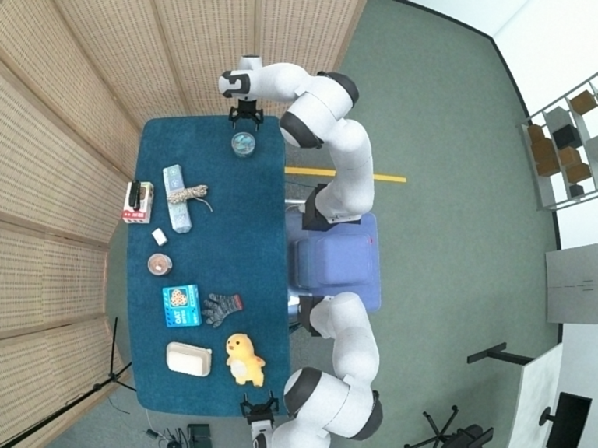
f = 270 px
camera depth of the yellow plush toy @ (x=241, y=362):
92.2 cm
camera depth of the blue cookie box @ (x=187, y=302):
97.9 cm
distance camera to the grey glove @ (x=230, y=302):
104.7 cm
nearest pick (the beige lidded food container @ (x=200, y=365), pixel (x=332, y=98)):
Pixel (x=332, y=98)
